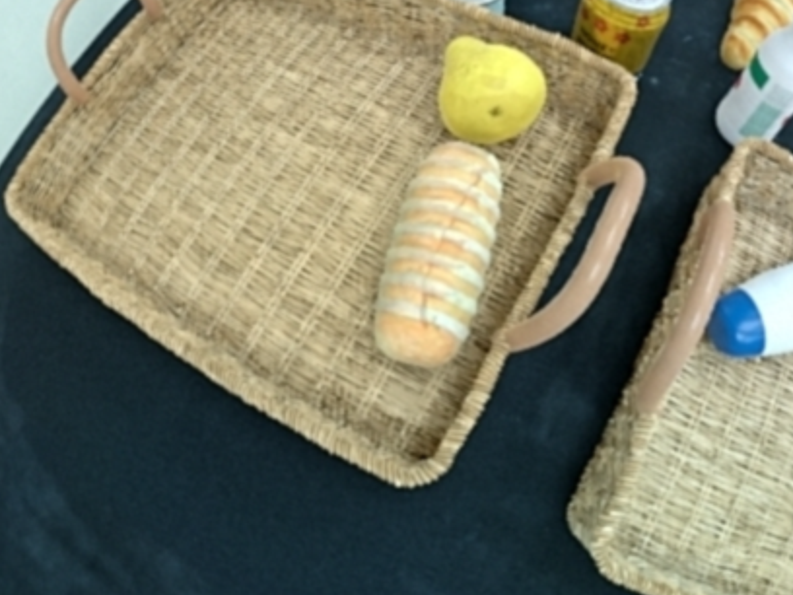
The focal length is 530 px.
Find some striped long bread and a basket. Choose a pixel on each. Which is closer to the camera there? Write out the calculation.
Striped long bread: pixel (459, 214), depth ≈ 29.6 cm
Basket: pixel (278, 308), depth ≈ 32.8 cm
Depths: 29.6 < 32.8
Closer: striped long bread
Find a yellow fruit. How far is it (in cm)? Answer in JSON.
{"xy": [494, 74], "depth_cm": 29.8}
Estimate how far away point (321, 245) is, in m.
0.337
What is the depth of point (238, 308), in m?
0.327
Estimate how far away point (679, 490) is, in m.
0.301
